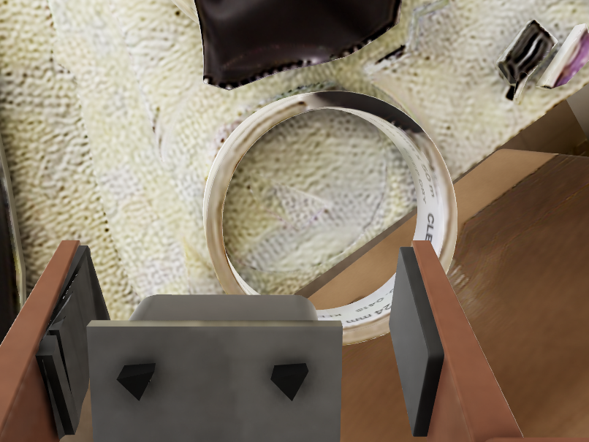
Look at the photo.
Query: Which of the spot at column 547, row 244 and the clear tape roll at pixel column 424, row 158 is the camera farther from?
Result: the spot at column 547, row 244
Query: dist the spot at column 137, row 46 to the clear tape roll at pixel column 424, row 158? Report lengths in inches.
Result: 4.4 inches
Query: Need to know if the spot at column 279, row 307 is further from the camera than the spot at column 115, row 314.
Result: no
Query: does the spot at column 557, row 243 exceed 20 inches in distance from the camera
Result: yes
